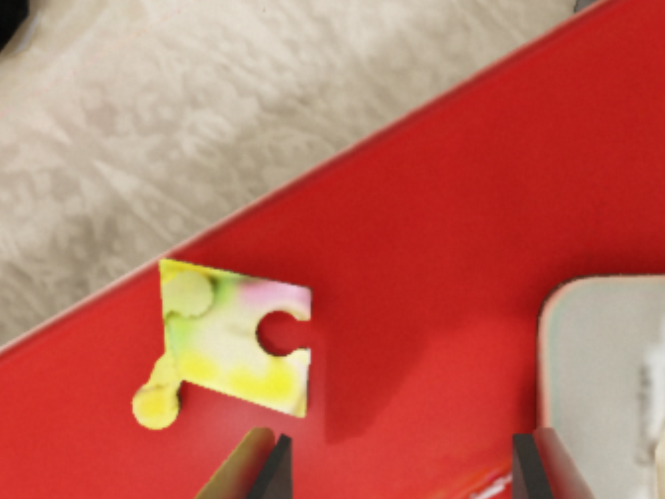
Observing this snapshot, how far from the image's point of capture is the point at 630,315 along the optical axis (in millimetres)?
118

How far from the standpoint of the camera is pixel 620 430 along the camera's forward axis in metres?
0.121

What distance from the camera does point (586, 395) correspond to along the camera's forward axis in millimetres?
121

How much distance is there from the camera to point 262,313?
0.430 ft

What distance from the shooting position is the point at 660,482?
123mm
